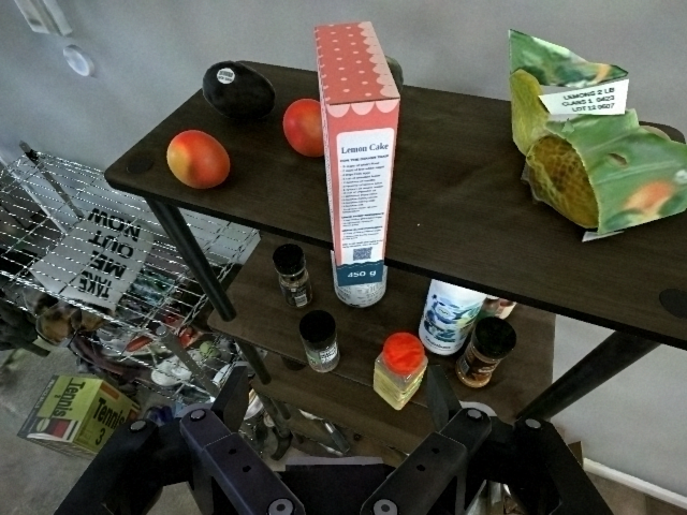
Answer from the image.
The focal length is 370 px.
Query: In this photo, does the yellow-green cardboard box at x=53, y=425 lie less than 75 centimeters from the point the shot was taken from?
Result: No.
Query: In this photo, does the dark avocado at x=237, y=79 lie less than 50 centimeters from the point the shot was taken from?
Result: Yes.
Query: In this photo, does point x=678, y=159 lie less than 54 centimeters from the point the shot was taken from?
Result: Yes.
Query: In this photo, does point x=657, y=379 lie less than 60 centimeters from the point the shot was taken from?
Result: No.
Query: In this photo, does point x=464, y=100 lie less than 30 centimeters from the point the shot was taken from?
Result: No.
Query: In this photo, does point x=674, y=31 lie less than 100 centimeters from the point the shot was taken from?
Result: Yes.
